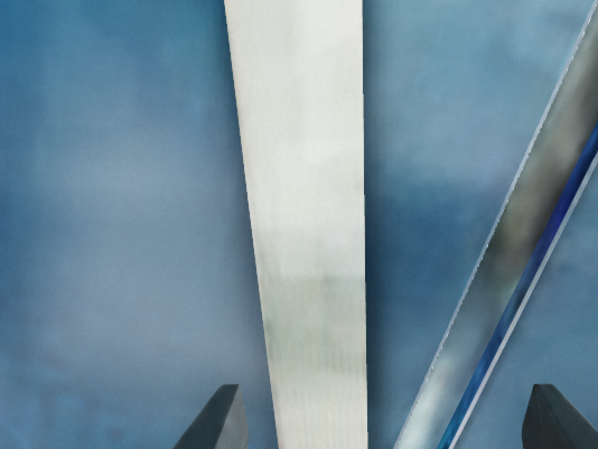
Give me the side offset to the spot at (x=97, y=290), measured from the fingertips. Give it in mm.
left 59 millimeters

Give me the side offset to the spot at (x=48, y=83), measured from the fingertips. Give it in mm.
left 60 millimeters

Project the fingertip-to-spot at (x=48, y=83) vector onto the approach axis: how long is it in mm?
38 millimeters

